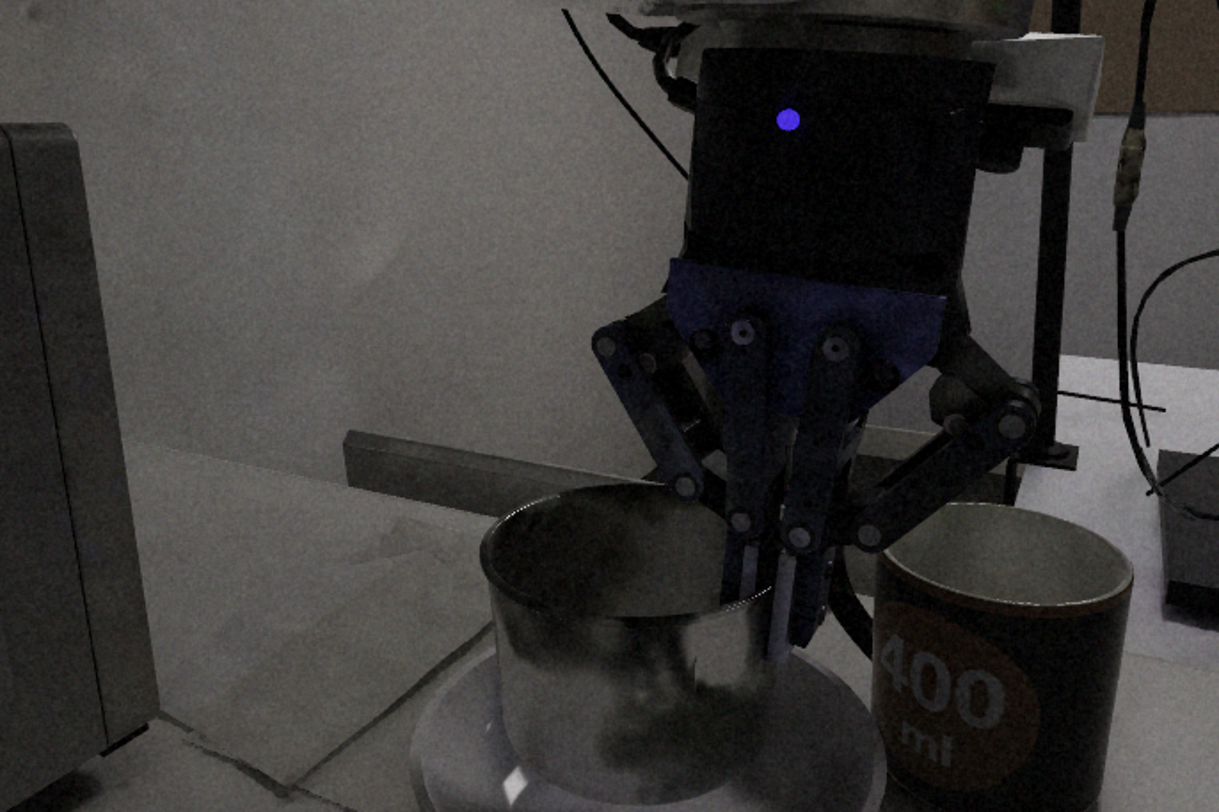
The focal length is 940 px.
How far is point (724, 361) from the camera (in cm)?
25.8
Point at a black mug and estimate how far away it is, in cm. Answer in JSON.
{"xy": [1015, 683], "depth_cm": 32.6}
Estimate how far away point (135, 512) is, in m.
0.642
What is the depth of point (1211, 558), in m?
0.808
